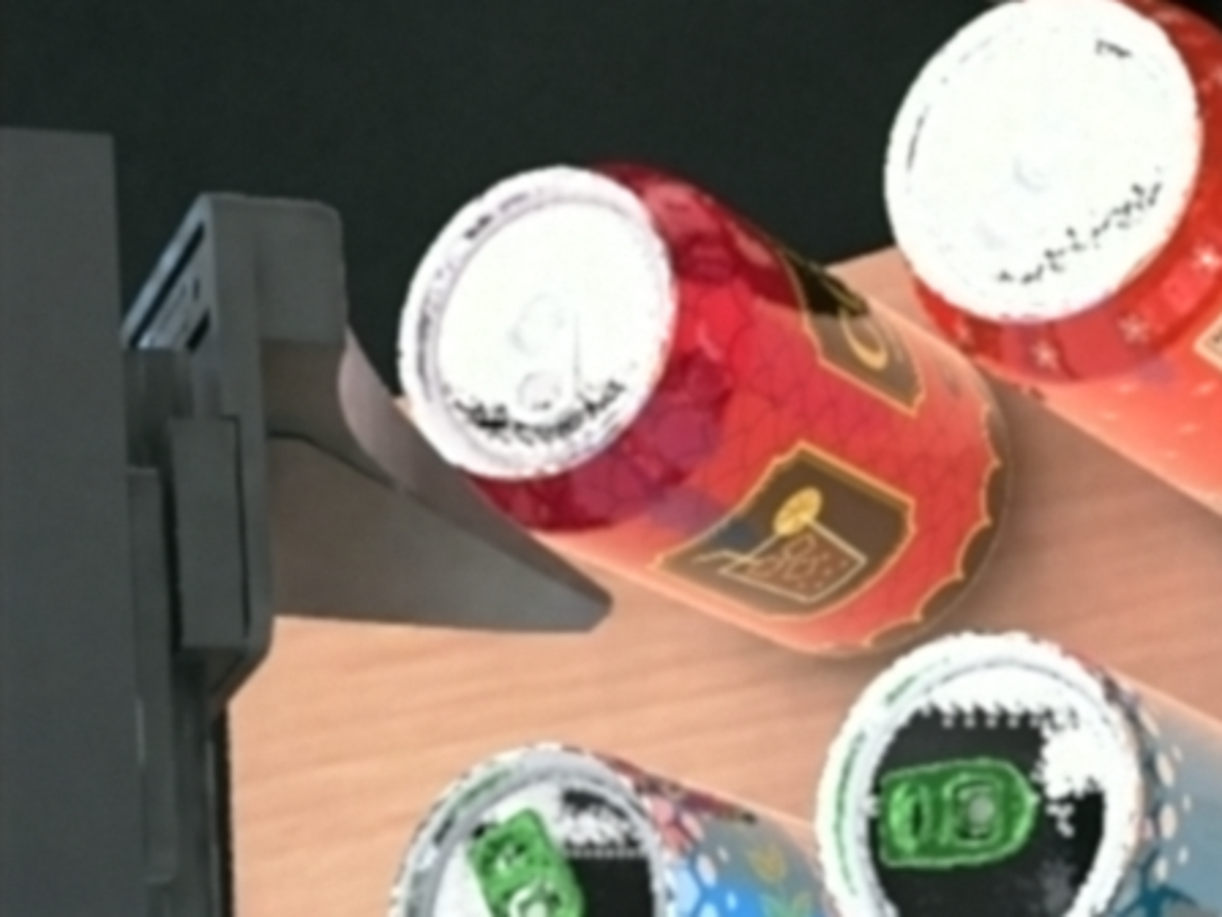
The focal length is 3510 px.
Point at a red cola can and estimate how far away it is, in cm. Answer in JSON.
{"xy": [789, 394], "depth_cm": 59.6}
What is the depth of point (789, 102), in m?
0.781
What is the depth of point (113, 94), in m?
0.880
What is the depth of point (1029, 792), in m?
0.507
